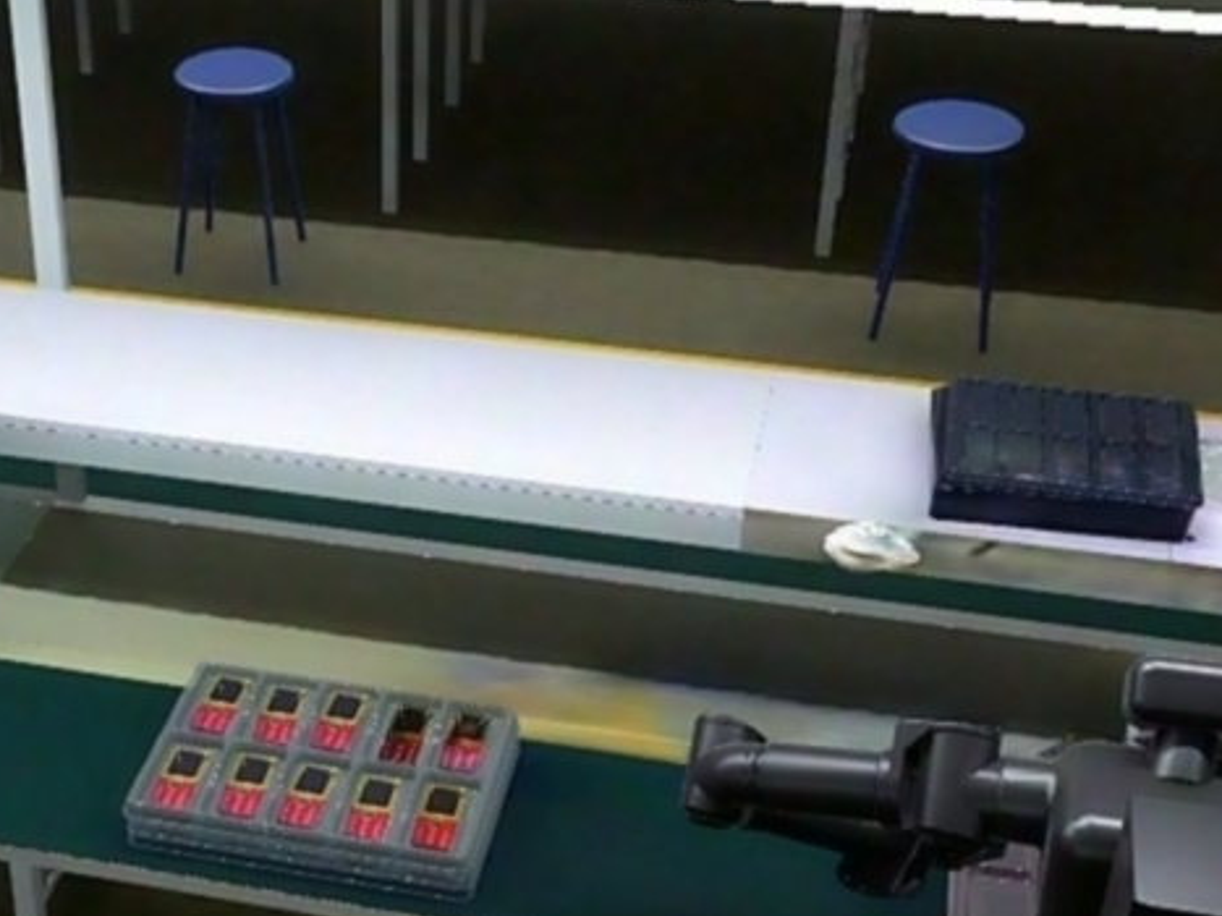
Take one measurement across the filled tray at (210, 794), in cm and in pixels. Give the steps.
Real span ≈ 49.6 cm
Edge pixels: (160, 735), (496, 791)
Apparent span = sqrt((496 - 160)^2 + (791 - 735)^2) = 341 px
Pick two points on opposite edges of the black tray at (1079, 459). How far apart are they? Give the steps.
Real span ≈ 33.4 cm
Edge pixels: (945, 427), (1200, 456)
Apparent span = sqrt((1200 - 945)^2 + (456 - 427)^2) = 257 px
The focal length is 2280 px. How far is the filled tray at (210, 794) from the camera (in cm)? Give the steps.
Depth = focal length * real span / apparent span = 2280 * 49.6 / 341 = 331.6 cm
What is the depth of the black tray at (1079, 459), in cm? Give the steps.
Depth = focal length * real span / apparent span = 2280 * 33.4 / 257 = 296.3 cm
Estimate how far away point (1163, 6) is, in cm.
226.2
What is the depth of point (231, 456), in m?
3.325
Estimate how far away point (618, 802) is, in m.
3.266
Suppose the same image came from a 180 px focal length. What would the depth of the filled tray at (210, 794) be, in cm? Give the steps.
Depth = focal length * real span / apparent span = 180 * 49.6 / 341 = 26.2 cm
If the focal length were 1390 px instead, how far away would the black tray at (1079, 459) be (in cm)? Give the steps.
Depth = focal length * real span / apparent span = 1390 * 33.4 / 257 = 180.6 cm
